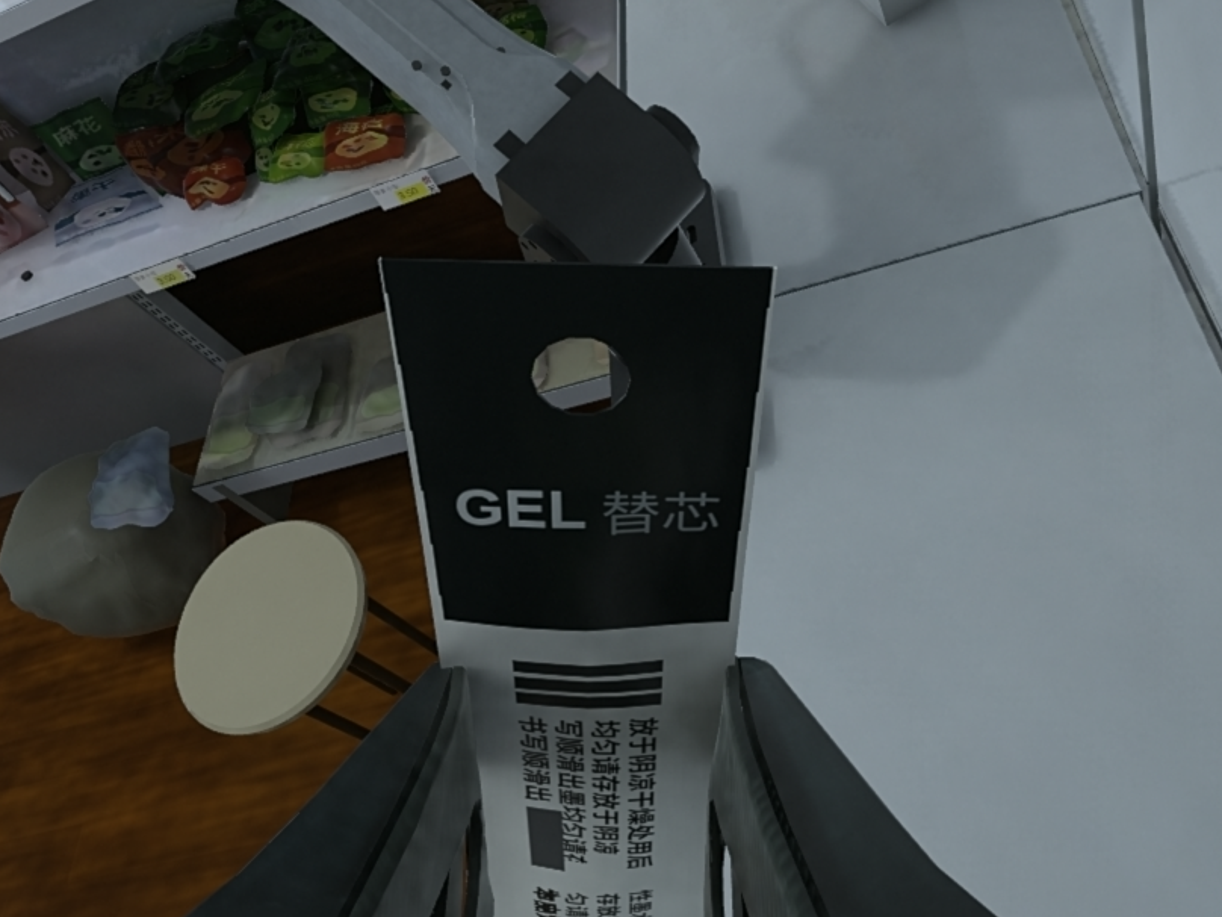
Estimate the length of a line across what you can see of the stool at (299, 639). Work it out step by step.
Real size: about 27.2 cm
Endpoints: (210, 729), (364, 575)
Apparent size = sqrt((364 - 210)^2 + (729 - 575)^2) = 218 px
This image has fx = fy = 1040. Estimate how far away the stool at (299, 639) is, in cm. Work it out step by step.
Distance from the camera = focal length * real size / apparent size = 1040 * 27.2 / 218 = 129.8 cm
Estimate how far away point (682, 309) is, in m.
0.070
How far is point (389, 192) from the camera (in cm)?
139.8
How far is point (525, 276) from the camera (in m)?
0.068
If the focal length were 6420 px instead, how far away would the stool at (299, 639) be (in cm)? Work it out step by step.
Distance from the camera = focal length * real size / apparent size = 6420 * 27.2 / 218 = 801.0 cm
